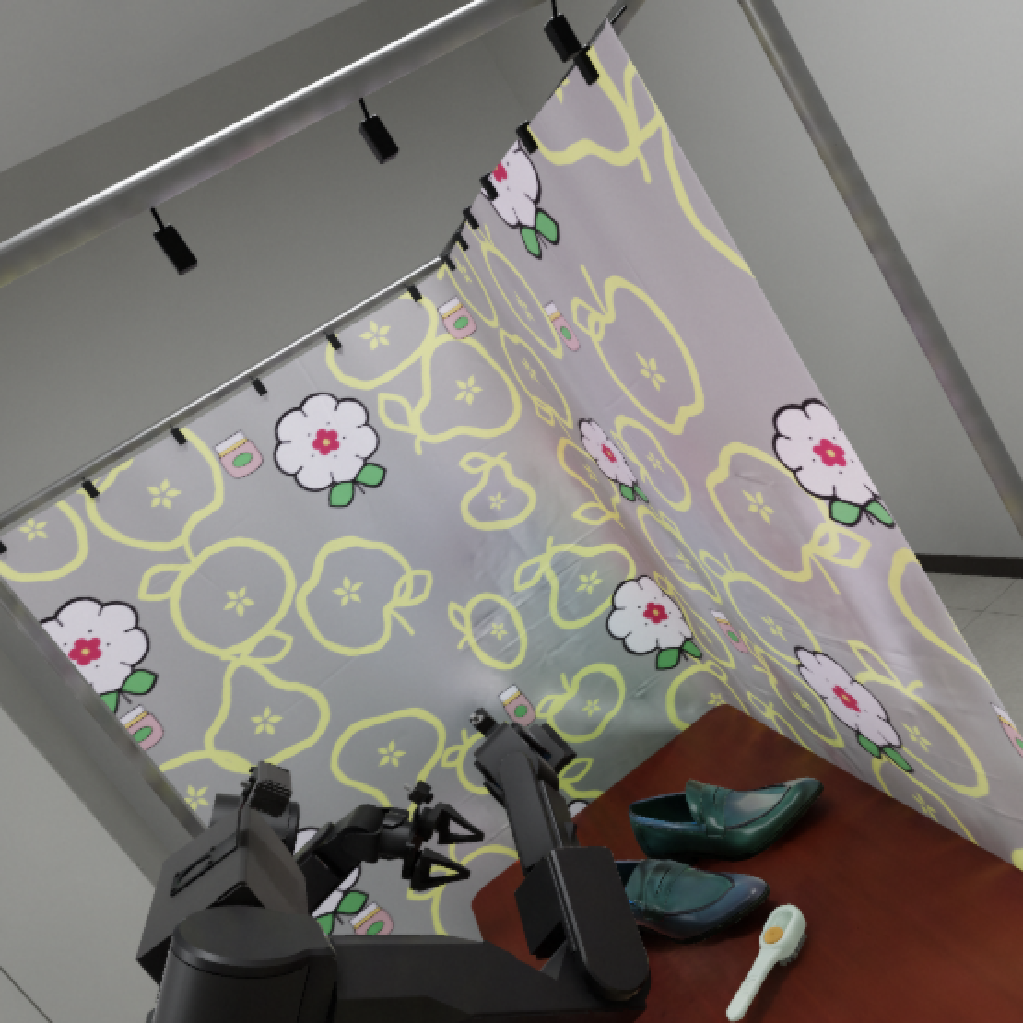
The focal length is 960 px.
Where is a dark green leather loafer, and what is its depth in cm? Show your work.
Location: (703, 894)
Opposite edges: (679, 943), (694, 868)
Apparent span = sqrt((694 - 679)^2 + (943 - 868)^2) = 76 px
Real span: about 9.9 cm
Distance = focal length * real span / apparent span = 960 * 9.9 / 76 = 125.1 cm
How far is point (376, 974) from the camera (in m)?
0.874
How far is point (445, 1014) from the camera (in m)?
0.883
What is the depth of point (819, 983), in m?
1.103
